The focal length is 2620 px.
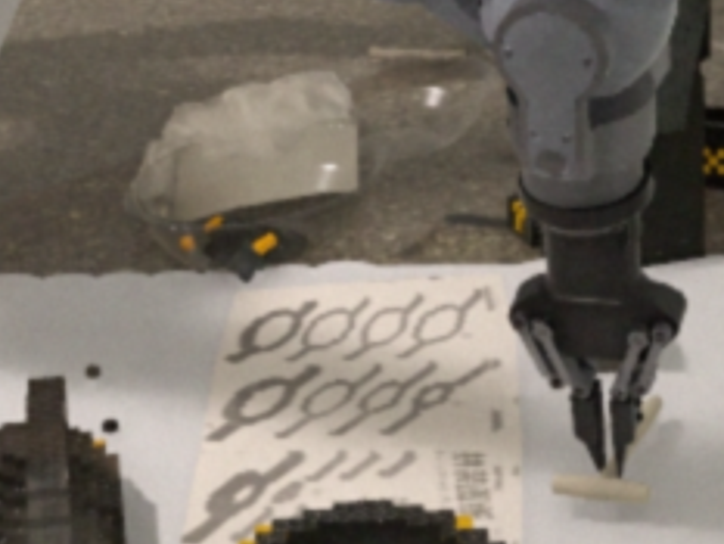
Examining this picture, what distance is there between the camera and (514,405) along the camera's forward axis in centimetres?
158.0

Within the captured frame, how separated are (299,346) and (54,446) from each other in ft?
0.981

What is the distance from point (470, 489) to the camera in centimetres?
147.4

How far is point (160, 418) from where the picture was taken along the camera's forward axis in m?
1.595

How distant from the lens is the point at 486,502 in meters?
1.459

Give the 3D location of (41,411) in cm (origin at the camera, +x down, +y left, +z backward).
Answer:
(7.8, 17.8, -145.9)

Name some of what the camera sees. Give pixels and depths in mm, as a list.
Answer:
- crumpled bag (240,129): 1940 mm

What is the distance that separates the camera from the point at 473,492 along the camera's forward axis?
1.471 metres

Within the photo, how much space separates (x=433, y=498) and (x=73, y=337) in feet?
1.169

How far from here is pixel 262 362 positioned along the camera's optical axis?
166.2 cm

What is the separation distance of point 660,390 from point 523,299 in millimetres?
234

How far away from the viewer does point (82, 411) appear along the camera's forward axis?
1610mm

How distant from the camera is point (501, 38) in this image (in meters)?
1.250

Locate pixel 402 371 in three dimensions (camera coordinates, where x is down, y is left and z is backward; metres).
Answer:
(0.062, -0.025, -1.637)

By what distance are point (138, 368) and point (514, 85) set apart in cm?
48.5
